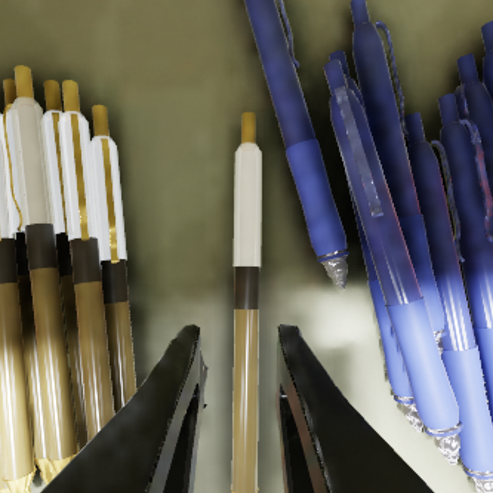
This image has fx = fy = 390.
**Should the TCP slide left or right to align with the blue pen near [268, 15]?**
right

**With a tolerance of 4 cm, is the gripper pointed at the gold tipped pen near [246, 153]? (Y/N)**
Y

**How far is it from the fingertips to the point at [428, 179]?**
about 9 cm

**gripper pushed 20 cm where it points... still short of the blue pen near [268, 15]? (Y/N)**
N

**Moving forward 4 cm along where it's aimed, does the hand stay short of the gold tipped pen near [246, 153]? (Y/N)**
Y

